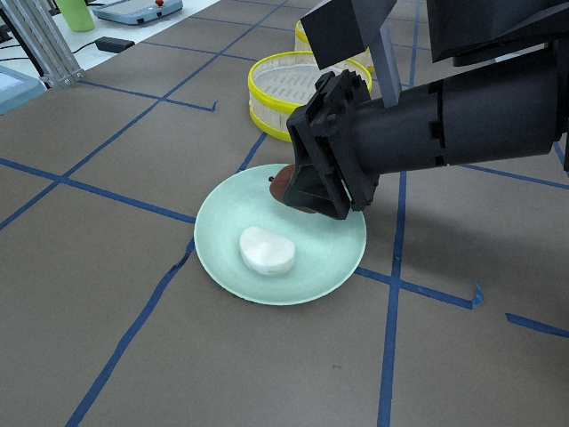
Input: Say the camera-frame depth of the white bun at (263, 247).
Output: around 0.267 metres
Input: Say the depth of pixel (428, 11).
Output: around 0.140 metres
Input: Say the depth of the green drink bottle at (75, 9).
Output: around 0.919 metres
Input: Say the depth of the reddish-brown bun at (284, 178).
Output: around 0.269 metres
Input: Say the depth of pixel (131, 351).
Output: around 0.242 metres
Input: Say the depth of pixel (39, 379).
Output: around 0.228 metres
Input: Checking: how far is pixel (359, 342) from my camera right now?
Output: around 0.250 metres
